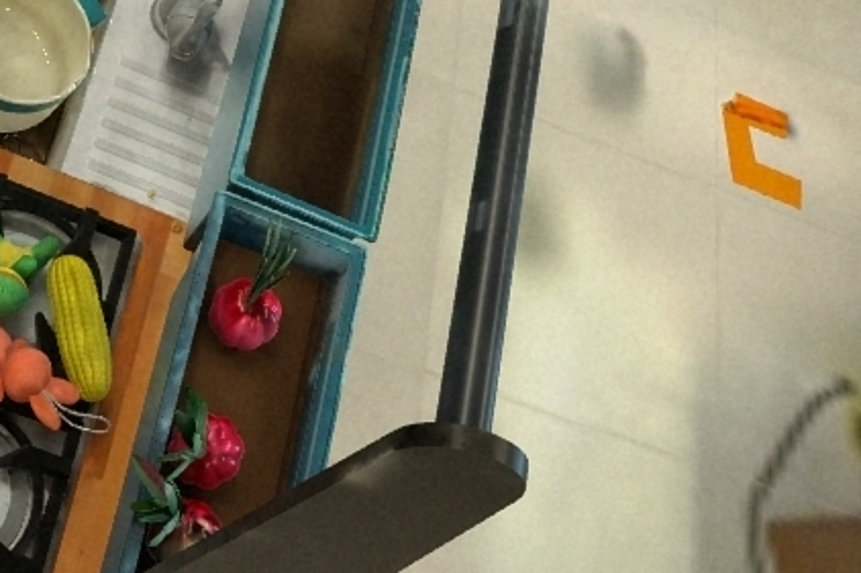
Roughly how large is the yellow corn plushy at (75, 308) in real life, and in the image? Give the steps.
Real size ~ 9.3 cm
Edges: (65, 255), (95, 401)
Apparent size = sqrt((95 - 65)**2 + (401 - 255)**2) = 149 px
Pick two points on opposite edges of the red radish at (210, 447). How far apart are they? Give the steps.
Real size ~ 3.9 cm
Edges: (173, 430), (238, 460)
Apparent size = sqrt((238 - 173)**2 + (460 - 430)**2) = 72 px
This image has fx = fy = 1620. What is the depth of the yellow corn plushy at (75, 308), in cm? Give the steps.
Distance = focal length * real size / apparent size = 1620 * 9.3 / 149 = 101.1 cm
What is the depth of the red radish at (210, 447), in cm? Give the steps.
Distance = focal length * real size / apparent size = 1620 * 3.9 / 72 = 87.8 cm
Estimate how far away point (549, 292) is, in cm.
197.8
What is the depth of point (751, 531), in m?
1.93
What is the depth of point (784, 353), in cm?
207.9
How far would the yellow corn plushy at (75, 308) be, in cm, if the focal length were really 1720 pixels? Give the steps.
Distance = focal length * real size / apparent size = 1720 * 9.3 / 149 = 107.4 cm
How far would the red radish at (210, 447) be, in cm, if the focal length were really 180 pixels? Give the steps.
Distance = focal length * real size / apparent size = 180 * 3.9 / 72 = 9.8 cm
